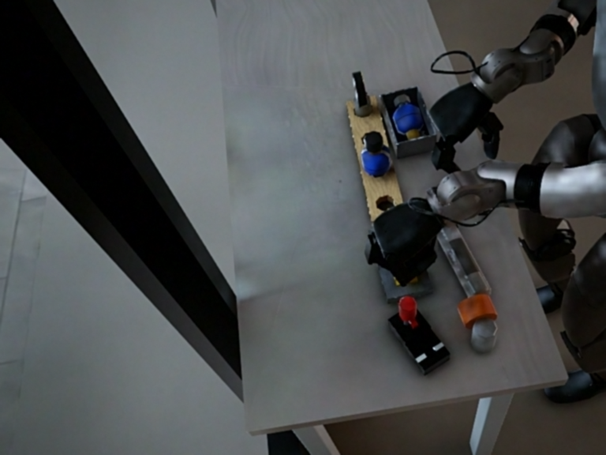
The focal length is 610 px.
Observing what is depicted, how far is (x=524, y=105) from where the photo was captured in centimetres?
201.1

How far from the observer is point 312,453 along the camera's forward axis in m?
1.224

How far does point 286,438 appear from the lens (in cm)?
139.0

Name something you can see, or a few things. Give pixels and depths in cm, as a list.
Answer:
- gauge (366, 110): 108.8 cm
- vessel (380, 160): 98.3 cm

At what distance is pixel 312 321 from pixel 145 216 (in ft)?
1.047

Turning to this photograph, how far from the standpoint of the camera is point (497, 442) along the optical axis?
4.860ft

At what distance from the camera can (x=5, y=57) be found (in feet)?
1.729

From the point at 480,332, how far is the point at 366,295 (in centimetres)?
19.1

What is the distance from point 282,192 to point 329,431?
77.6 centimetres

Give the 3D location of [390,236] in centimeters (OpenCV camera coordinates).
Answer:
(11.7, 1.2, 81.0)

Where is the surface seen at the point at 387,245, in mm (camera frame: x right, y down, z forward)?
(113, 24, 806)

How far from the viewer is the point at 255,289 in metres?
0.977

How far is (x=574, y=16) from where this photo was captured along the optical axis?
905mm

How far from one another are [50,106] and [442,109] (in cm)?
57.6

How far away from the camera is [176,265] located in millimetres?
850

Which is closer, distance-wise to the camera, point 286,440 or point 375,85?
point 375,85

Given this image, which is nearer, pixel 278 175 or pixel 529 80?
pixel 529 80

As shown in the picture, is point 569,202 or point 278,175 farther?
point 278,175
